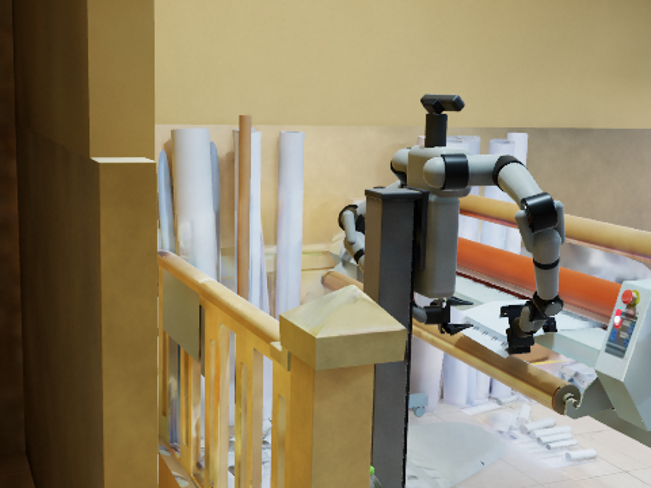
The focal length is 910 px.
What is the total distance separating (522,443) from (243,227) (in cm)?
154.3

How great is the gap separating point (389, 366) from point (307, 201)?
1.648m

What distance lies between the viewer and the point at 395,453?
2.569 meters

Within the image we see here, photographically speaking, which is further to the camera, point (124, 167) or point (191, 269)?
point (191, 269)

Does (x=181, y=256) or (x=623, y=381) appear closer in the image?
(x=623, y=381)

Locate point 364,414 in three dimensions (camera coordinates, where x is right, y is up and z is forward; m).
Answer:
(0.095, -0.418, 2.238)

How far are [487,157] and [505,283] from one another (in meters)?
0.763

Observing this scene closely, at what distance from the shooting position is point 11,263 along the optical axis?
359.6cm

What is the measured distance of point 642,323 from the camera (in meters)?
2.300

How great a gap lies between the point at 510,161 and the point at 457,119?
1.993 metres

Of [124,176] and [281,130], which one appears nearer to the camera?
[124,176]

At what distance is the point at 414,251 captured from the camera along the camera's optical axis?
2496 millimetres

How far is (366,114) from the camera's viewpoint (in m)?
4.091

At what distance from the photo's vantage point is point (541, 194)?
216.4 cm

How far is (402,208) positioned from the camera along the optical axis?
244.8 centimetres

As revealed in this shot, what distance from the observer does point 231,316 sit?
2.914m

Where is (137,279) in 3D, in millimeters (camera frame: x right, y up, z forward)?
(-390, -75, 1892)

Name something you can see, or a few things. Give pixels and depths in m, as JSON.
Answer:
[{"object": "leaning vinyl roll", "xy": [292, 168], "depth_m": 3.881}, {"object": "brown tube", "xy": [246, 202], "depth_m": 3.677}, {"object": "tall white rolls", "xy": [197, 202], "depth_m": 3.651}]
